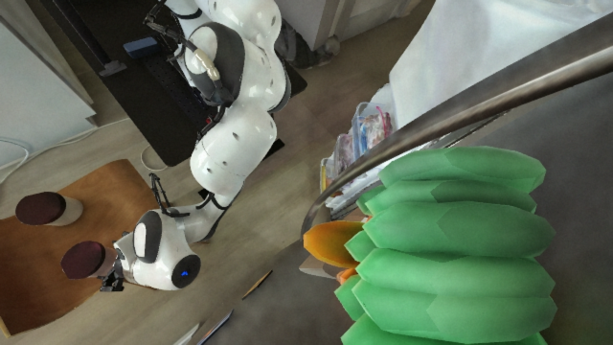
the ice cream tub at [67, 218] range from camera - 682 millimeters
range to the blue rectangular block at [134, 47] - 768 millimeters
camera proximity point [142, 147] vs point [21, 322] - point [21, 322]
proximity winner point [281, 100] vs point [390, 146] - point [390, 146]
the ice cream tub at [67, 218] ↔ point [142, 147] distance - 862 millimeters
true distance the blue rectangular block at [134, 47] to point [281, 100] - 666 millimeters
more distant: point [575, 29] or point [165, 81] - point [165, 81]
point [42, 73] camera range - 1042 millimeters
